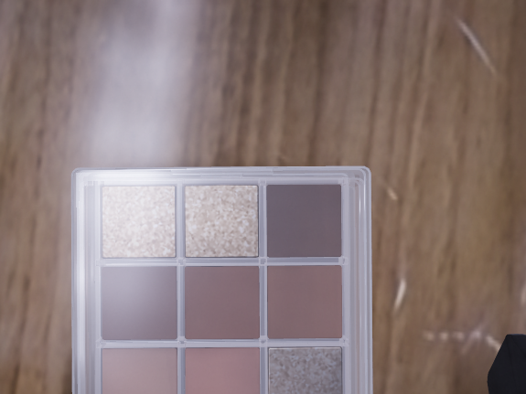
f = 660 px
> By how much, and which way, is the eyeshadow palette off to the side of the gripper? (Unit: cm)
About 0.4 cm to the right.
> Straight-line distance, gripper fingertips to pixel (x=188, y=11)? (Unit: cm)
My estimate: 8.9 cm.
> aim check on pixel (x=516, y=128), tolerance 4 cm
True or false?
False.
> What lateral offset do the fingertips have to make up to be aligned with pixel (x=303, y=147)? (Unit: cm)
It comes to 1.6 cm to the right.
